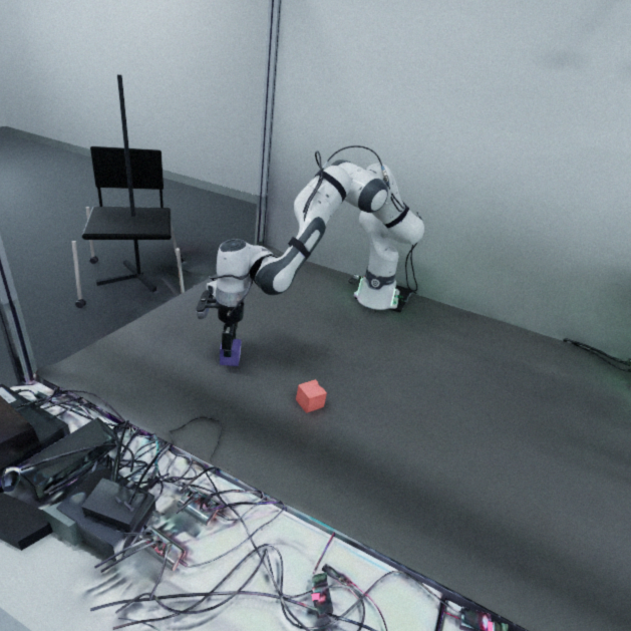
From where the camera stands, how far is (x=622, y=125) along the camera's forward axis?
4.586ft

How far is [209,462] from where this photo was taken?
106.3 cm

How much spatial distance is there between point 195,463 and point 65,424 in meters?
0.325

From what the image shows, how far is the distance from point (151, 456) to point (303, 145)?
1381 mm

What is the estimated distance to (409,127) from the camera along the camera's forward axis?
1.670 meters

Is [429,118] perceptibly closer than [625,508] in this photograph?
No

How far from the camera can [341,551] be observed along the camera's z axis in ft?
3.059

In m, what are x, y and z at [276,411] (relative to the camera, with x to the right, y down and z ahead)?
(-0.110, 0.270, 1.240)

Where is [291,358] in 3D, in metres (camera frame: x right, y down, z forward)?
(-0.079, 0.142, 1.451)

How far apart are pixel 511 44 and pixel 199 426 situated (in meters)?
1.521

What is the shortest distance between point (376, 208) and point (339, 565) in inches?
37.17

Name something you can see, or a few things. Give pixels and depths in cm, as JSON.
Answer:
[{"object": "red block", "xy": [312, 394], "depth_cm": 123.6}]

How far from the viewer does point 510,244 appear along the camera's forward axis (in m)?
1.698

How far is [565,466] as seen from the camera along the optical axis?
119.4cm

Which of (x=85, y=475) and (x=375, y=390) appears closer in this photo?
(x=85, y=475)

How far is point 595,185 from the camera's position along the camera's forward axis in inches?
58.93

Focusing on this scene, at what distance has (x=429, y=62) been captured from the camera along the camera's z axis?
1.548 meters

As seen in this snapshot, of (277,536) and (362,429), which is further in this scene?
(362,429)
